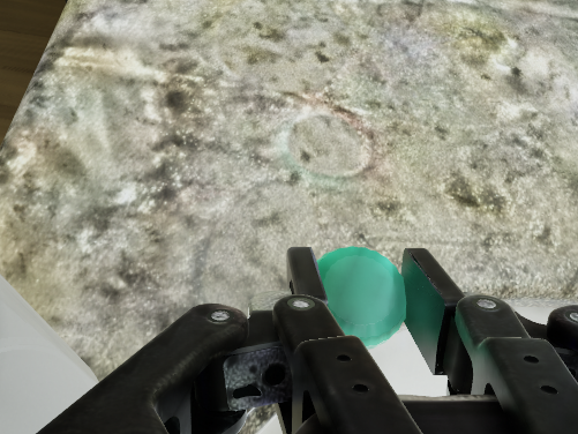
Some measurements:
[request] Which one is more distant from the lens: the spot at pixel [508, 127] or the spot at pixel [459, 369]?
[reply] I'd go with the spot at pixel [508, 127].
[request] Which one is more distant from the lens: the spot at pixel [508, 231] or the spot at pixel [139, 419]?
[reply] I'd go with the spot at pixel [508, 231].
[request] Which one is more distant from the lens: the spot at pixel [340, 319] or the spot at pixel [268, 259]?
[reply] I'd go with the spot at pixel [268, 259].
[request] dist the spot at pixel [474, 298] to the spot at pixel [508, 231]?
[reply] Close to 131mm.
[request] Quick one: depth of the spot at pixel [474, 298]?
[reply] About 134mm.
